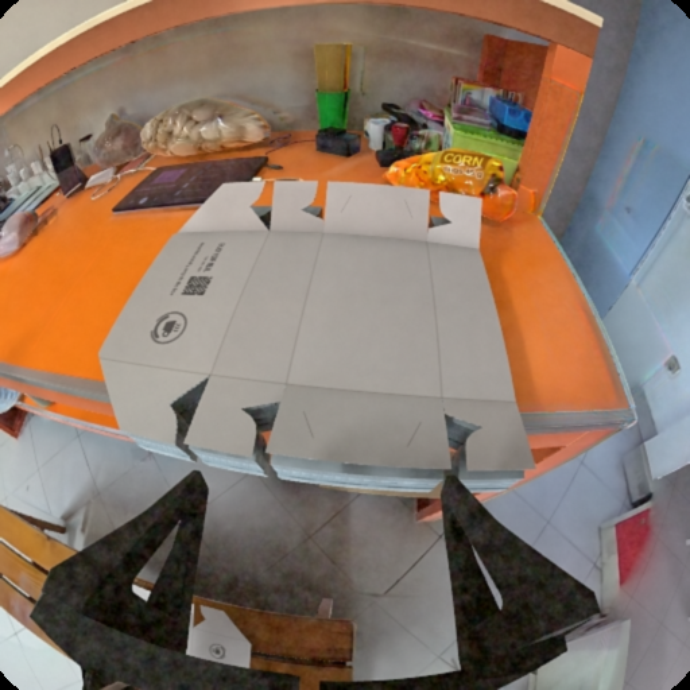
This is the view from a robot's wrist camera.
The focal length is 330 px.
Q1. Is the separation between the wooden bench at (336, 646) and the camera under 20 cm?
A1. No

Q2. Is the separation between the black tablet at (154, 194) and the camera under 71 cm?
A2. Yes

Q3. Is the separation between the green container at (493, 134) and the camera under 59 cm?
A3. Yes

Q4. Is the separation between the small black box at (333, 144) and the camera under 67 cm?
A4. Yes

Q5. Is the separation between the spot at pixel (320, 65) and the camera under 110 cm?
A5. Yes

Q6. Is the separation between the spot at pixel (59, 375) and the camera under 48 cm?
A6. Yes

